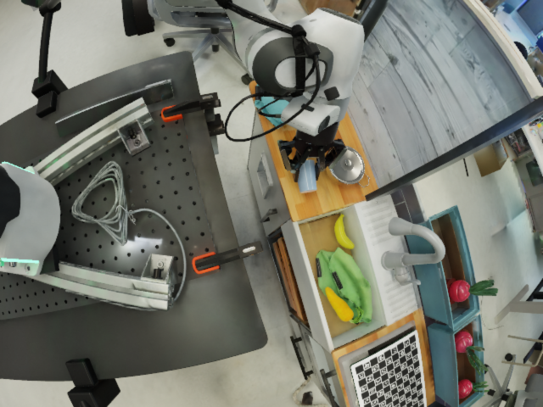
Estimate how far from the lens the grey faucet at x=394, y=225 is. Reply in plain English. About 45.6 cm from the camera.
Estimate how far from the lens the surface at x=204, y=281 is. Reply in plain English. About 38.4 cm from the camera.
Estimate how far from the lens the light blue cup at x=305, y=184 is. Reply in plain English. About 54.9 cm from the camera.
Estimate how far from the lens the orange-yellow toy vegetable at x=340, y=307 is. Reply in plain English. About 59.3 cm from the camera.
